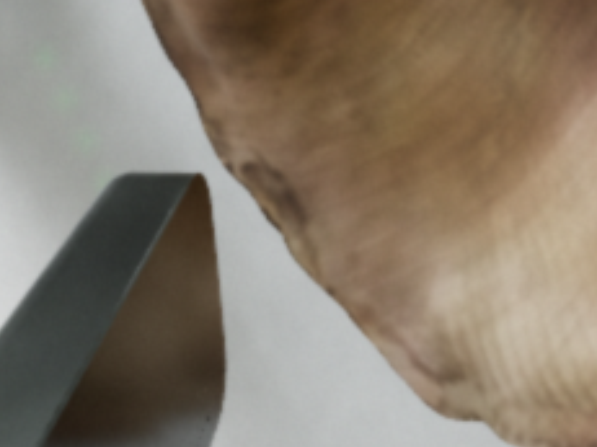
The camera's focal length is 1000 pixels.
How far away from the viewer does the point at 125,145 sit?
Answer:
It's about 265 millimeters away.
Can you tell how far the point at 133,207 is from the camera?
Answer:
Roughly 70 millimeters from the viewpoint.
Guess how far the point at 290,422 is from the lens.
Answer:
About 271 millimeters.
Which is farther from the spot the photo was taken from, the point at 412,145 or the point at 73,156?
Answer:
The point at 73,156 is deeper.
